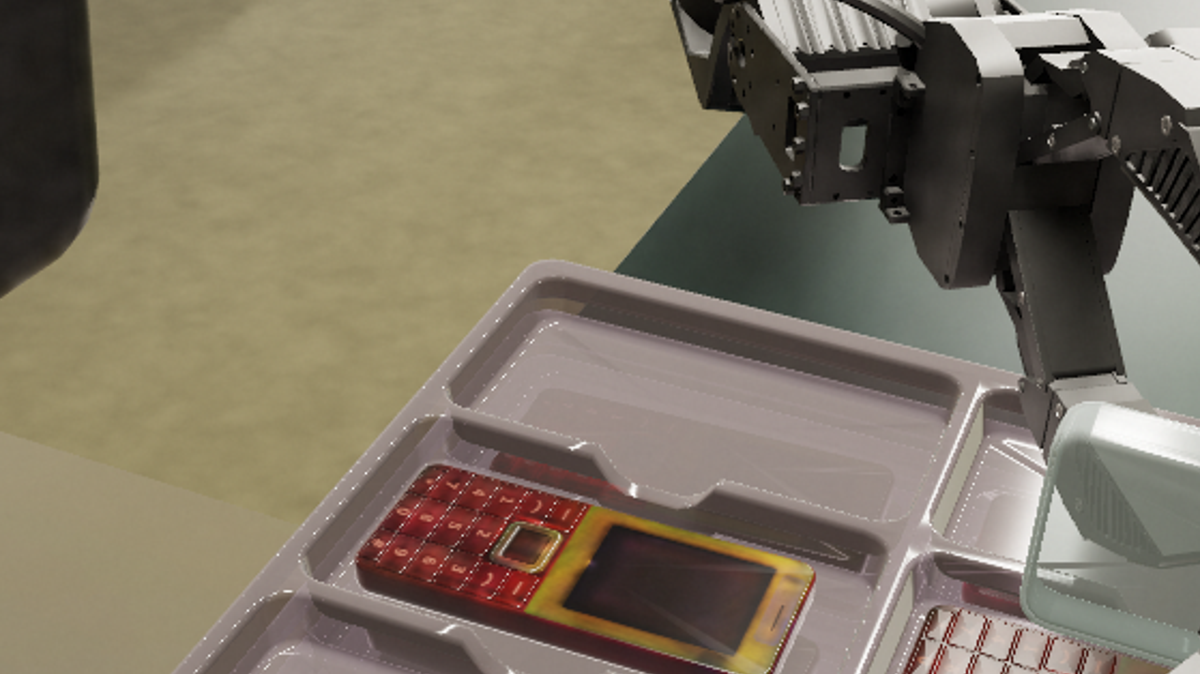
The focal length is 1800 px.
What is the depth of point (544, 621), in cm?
52.9
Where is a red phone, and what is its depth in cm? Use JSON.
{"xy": [612, 614], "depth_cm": 53.1}
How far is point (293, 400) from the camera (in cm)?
199.0
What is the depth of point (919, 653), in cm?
52.5
